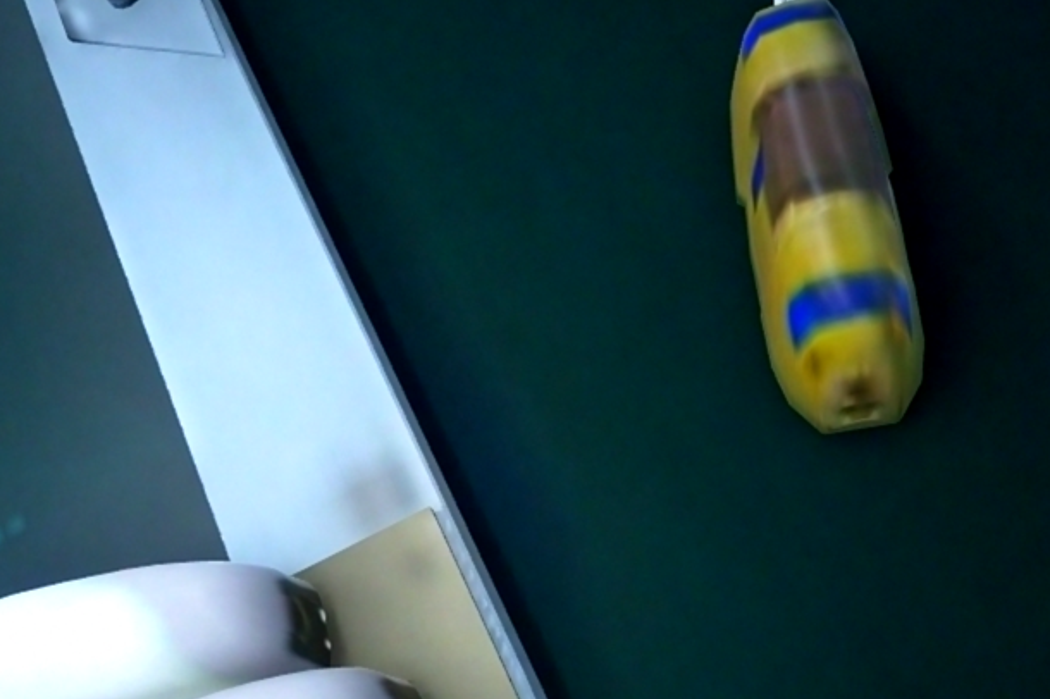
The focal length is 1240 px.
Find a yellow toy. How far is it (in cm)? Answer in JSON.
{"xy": [809, 133], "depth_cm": 23.8}
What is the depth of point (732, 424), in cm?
26.6
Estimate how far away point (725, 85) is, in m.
0.29
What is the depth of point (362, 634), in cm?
25.4
